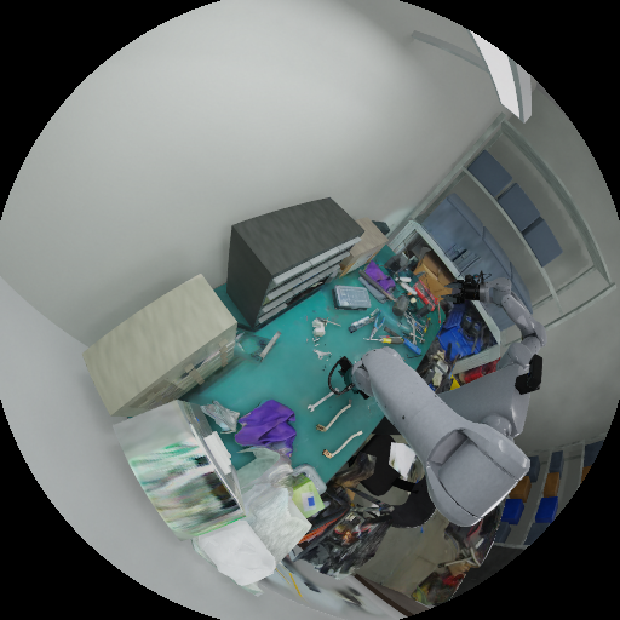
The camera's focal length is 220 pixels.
I'm trying to figure out how much farther back the beige parts cabinet at (139,345) is than the streaked storage box at (162,442). Any idea?
2.7 inches

What depth does the camera see the white plastic bag at (244,546) at?
9.1 inches

What's the front-to-back distance from the point at (216,417) to the purple cloth at (268,419), relative to the camera?
6.1 inches

Guess how far the point at (290,494) is from the lens.
16.3 inches

What's the camera depth reading for the point at (388,396)?
12.6 inches

